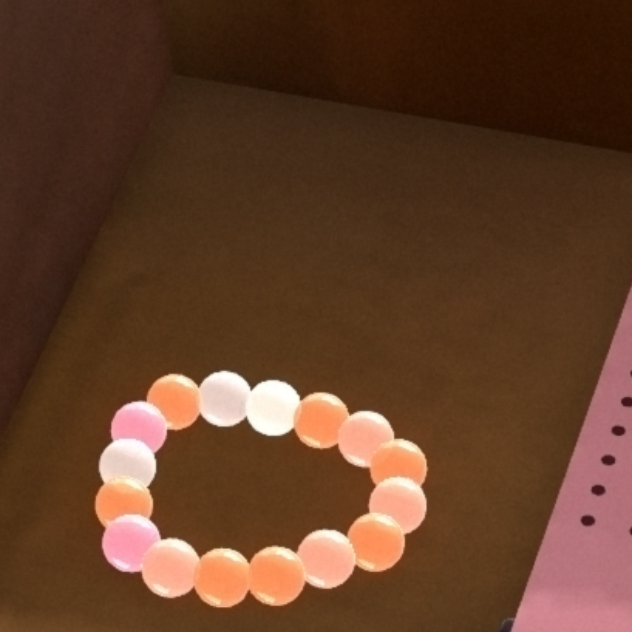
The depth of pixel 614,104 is 54 centimetres.
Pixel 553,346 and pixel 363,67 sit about 8 centimetres from each other.
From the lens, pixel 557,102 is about 54 centimetres away.
